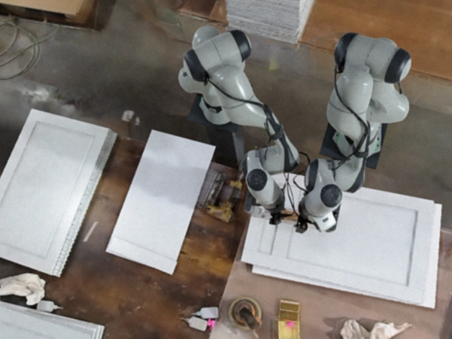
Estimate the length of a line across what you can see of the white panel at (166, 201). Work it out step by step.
True size ≈ 29.4 cm
Edge pixels: (129, 188), (193, 210)
Size in pixels = √((193 − 129)² + (210 − 188)²) = 68 px
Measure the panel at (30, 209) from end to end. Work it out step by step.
True size ≈ 65.2 cm
Edge pixels: (10, 260), (67, 118)
Size in pixels = √((67 − 10)² + (260 − 118)²) = 153 px
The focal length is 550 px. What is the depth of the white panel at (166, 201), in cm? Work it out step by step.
Distance from the camera = focal length × true size / size in pixels = 550 × 29.4 / 68 = 237.8 cm
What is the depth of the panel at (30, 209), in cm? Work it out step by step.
Distance from the camera = focal length × true size / size in pixels = 550 × 65.2 / 153 = 234.4 cm
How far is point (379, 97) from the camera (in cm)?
176.6
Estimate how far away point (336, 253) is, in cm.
205.9
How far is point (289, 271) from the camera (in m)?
2.060
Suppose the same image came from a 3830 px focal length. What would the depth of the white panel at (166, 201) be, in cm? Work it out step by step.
Distance from the camera = focal length × true size / size in pixels = 3830 × 29.4 / 68 = 1655.9 cm
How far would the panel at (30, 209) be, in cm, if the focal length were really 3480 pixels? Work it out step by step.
Distance from the camera = focal length × true size / size in pixels = 3480 × 65.2 / 153 = 1483.0 cm
